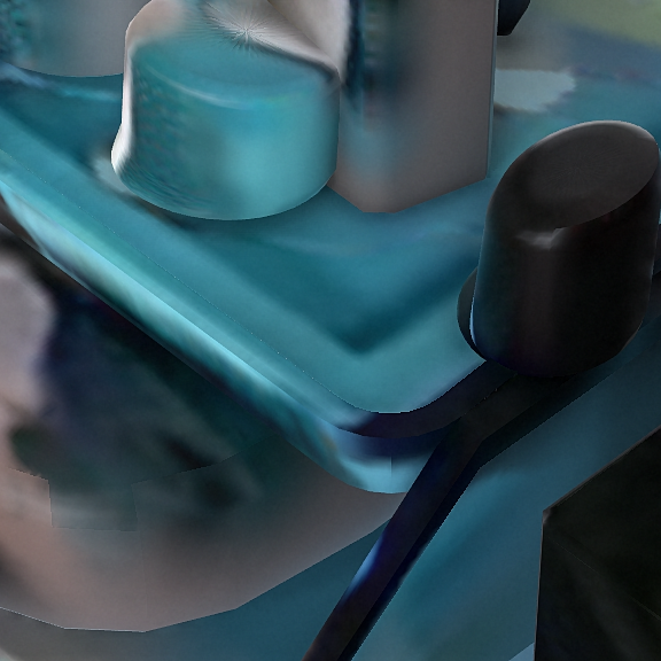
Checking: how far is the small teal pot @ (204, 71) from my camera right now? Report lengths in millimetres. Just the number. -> 612
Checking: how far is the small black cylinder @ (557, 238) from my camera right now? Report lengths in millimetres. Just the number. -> 554
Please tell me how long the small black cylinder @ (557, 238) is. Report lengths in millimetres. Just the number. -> 65
